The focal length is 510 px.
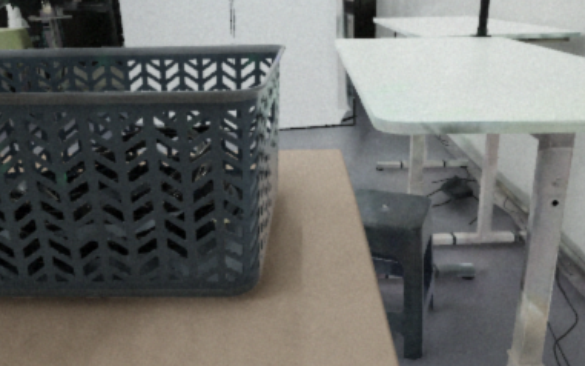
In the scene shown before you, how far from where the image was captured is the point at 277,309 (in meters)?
0.314

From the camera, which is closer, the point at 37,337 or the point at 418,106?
the point at 37,337

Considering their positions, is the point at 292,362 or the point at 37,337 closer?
the point at 292,362

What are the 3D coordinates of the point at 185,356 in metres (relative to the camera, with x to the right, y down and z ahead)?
(-0.056, 0.091, 0.278)

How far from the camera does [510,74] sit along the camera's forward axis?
103.1 cm

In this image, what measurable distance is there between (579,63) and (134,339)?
1.191m

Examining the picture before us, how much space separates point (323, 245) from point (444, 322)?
4.969ft

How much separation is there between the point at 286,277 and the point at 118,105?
0.507ft

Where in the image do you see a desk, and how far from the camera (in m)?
(441, 102), 0.803 m

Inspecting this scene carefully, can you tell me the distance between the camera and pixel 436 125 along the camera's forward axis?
69.0 cm

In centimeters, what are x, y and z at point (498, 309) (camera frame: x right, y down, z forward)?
(72.6, 44.3, 181.1)

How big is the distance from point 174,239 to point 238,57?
224mm

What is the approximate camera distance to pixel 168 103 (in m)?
0.276

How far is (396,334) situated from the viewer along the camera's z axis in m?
1.704

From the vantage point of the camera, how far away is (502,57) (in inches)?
49.87

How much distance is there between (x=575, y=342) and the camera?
5.382 ft

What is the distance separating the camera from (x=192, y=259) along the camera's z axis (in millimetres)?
315

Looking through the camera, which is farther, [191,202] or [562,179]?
[562,179]
